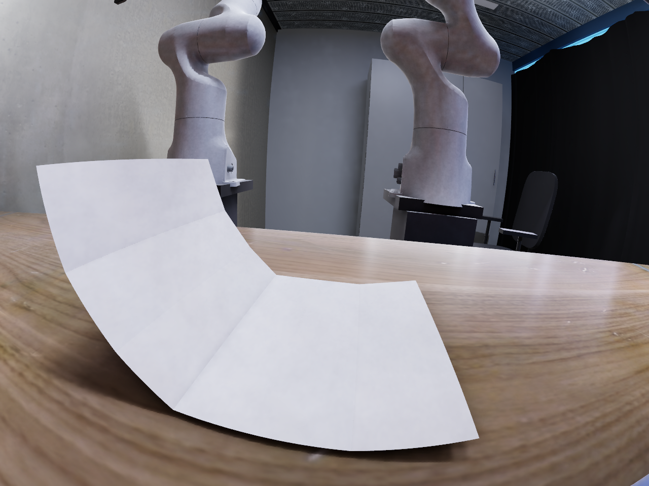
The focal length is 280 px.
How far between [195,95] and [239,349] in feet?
1.793

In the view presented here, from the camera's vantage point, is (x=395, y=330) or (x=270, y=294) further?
(x=270, y=294)

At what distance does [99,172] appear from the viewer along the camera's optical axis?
70 millimetres

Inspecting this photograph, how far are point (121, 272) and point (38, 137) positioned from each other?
86.7 cm

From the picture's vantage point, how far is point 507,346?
9.7 centimetres

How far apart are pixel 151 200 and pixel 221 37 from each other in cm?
53.6

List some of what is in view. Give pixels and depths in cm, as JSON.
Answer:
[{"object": "folded paper", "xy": [165, 298], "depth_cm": 8.2}]

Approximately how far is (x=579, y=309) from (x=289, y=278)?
182 millimetres

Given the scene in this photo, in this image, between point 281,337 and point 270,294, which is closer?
point 281,337

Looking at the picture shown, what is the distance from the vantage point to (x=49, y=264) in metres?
0.133

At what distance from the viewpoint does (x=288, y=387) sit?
0.241 feet

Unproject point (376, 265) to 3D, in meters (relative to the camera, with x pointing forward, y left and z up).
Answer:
(0.191, -0.036, -0.015)

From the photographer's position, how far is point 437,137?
463 millimetres

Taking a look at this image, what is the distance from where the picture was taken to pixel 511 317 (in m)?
0.121

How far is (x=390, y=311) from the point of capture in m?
0.117

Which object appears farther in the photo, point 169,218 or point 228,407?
point 169,218

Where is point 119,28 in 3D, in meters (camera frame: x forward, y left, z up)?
(0.620, 0.734, 0.768)

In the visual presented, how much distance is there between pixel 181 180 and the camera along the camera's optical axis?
4.54 inches
